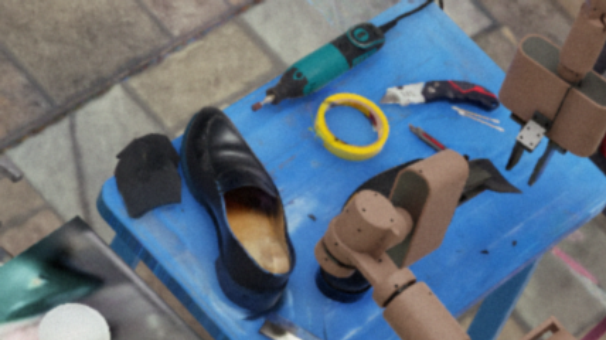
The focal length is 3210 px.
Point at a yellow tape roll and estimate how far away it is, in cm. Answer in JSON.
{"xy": [382, 122], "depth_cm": 438.0}
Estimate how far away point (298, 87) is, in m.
4.34
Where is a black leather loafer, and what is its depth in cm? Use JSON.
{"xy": [248, 271], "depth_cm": 412.2}
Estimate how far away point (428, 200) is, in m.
4.00
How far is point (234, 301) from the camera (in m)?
4.16
